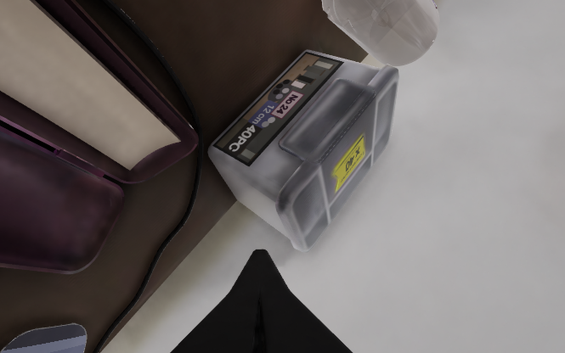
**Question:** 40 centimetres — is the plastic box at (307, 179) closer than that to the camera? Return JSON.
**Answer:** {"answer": true}

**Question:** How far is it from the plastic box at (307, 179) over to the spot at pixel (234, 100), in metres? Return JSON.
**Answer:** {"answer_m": 0.09}

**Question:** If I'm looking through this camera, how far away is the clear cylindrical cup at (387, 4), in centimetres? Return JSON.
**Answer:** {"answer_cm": 22}

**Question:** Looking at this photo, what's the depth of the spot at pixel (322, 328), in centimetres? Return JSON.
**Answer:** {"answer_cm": 6}

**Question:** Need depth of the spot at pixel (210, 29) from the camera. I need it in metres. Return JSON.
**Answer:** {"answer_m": 0.19}

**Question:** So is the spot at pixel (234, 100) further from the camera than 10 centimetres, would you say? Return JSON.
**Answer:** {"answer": true}

